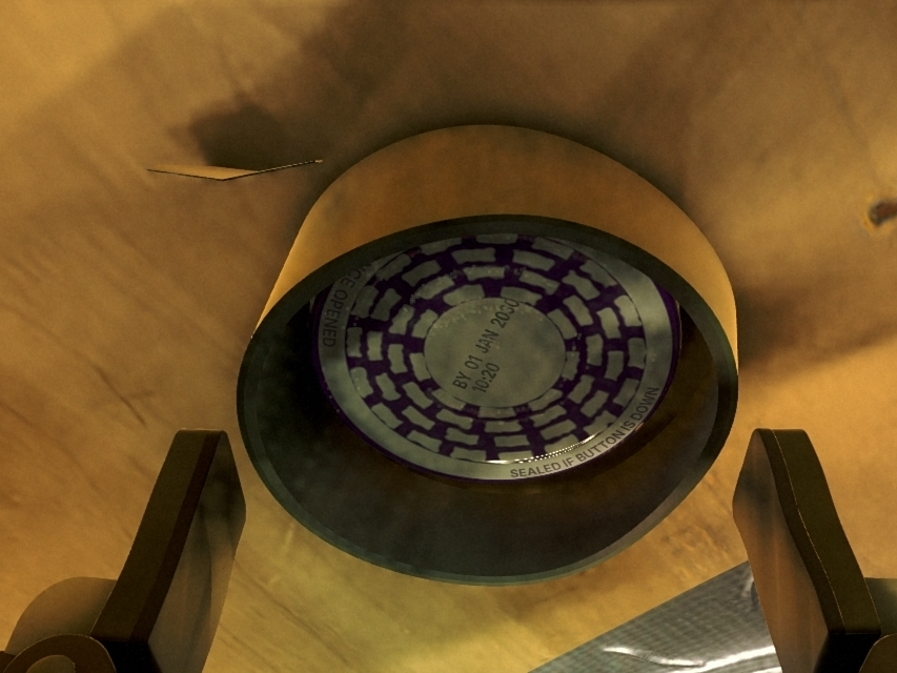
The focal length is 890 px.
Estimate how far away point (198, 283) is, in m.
0.158
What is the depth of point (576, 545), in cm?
17.2
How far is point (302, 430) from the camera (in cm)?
16.3
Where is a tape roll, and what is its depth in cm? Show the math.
Position in the image: (304, 478)
Endpoints: (282, 267), (714, 461)
Span in pixels = √((714 - 282)² + (461 - 267)²) = 474 px
Actual span ≈ 7.9 cm
Distance = focal length · actual span / span in pixels = 890 · 7.9 / 474 = 14.8 cm
